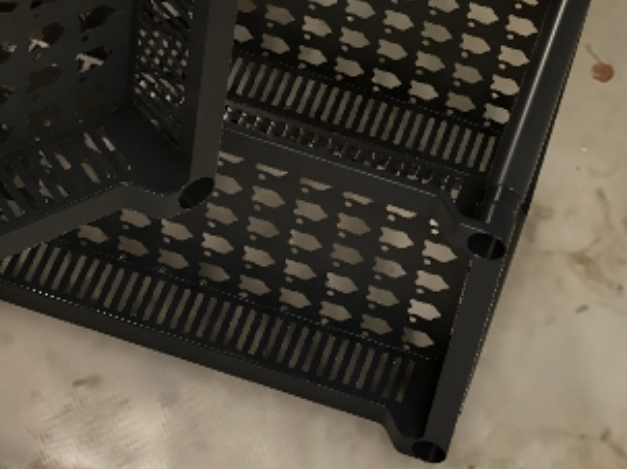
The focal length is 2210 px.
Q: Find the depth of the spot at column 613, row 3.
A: about 48.0 in
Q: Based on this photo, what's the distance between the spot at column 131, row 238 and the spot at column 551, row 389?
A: about 8.3 in
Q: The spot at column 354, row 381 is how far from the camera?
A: about 39.9 in
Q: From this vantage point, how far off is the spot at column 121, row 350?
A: about 40.6 in
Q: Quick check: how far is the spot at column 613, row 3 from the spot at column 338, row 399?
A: about 12.9 in
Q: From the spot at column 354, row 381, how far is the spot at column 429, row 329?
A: about 1.6 in
